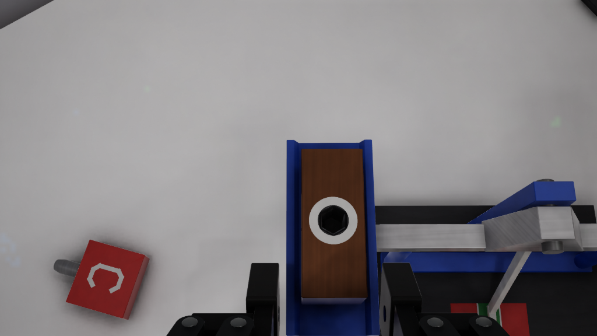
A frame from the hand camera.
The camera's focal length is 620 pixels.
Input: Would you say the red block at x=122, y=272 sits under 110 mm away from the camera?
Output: No.
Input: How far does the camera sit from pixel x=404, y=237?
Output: 198 mm.
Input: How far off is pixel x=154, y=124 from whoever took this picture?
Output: 278 mm.
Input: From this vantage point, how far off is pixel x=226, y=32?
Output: 292 mm.
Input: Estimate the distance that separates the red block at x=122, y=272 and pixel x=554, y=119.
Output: 199 mm.
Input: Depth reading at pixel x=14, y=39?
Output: 291 mm.
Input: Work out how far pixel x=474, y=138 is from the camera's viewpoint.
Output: 276 mm.
